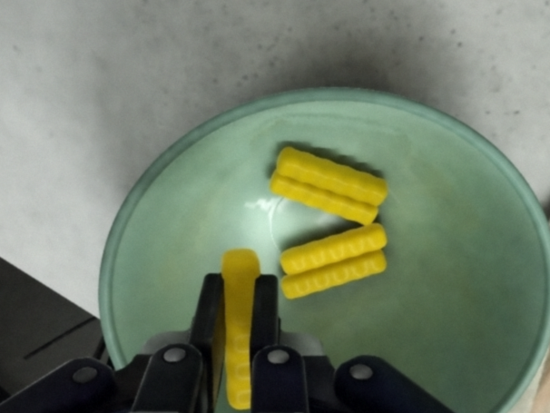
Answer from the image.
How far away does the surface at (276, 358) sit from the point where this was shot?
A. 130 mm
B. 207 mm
A.
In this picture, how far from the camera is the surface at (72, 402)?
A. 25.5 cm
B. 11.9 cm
B.
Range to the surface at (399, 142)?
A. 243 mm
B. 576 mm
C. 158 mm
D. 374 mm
A.
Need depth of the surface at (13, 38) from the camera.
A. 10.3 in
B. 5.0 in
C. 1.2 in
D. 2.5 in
A.
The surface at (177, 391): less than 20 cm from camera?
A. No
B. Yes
B.
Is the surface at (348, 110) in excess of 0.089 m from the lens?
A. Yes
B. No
A.
